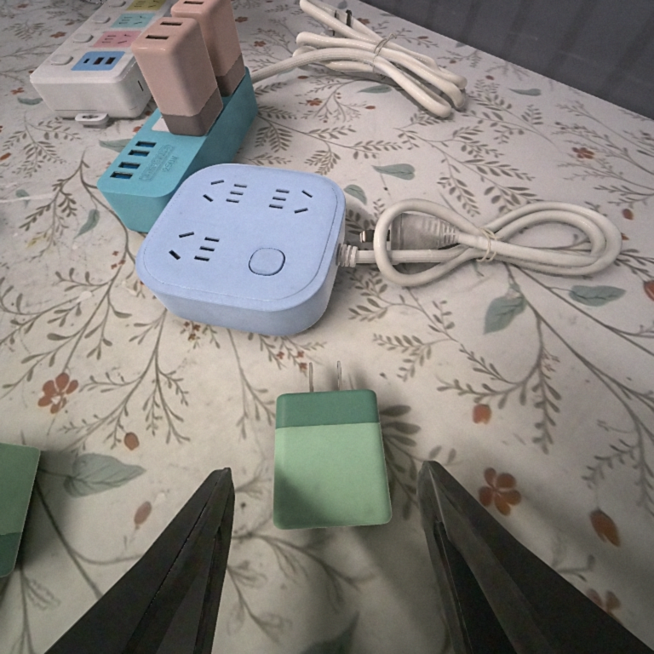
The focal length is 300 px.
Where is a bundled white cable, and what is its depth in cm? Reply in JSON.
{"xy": [406, 231], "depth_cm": 16.5}
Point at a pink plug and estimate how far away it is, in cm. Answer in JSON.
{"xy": [182, 88], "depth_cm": 16.9}
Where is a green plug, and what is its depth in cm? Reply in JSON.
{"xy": [333, 452], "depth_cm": 10.7}
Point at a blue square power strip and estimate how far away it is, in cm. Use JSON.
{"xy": [285, 223], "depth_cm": 15.5}
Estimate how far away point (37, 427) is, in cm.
13.9
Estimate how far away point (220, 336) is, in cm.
16.0
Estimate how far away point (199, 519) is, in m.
0.072
